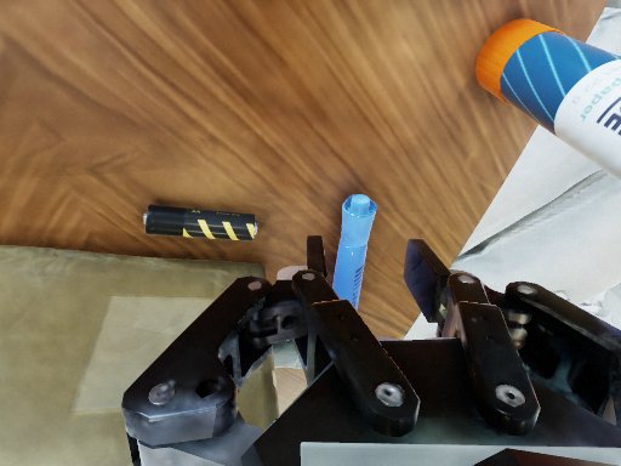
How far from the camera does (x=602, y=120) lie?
9.7 centimetres

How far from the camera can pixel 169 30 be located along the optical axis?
121mm

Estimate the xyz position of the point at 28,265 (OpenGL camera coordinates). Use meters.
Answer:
(-0.124, -0.014, -0.158)

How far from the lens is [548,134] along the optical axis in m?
0.53

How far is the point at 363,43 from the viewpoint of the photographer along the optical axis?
13.4 centimetres

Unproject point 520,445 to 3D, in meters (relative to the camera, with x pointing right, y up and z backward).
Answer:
(0.041, -0.041, -0.069)

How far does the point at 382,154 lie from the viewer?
169 mm

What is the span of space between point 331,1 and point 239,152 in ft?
0.22

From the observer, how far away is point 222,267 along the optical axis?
0.622 feet

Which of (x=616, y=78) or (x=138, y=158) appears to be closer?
(x=616, y=78)

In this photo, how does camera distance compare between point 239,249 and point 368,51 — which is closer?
point 368,51

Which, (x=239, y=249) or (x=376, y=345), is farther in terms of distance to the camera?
(x=239, y=249)

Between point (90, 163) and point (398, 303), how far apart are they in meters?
0.20

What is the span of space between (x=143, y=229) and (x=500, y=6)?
0.583 feet

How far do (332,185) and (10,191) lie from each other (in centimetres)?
13.9

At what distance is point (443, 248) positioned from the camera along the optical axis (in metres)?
0.22

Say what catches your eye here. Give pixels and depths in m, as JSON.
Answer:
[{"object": "glue stick", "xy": [519, 58], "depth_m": 0.125}]

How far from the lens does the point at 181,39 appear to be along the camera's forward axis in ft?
0.41
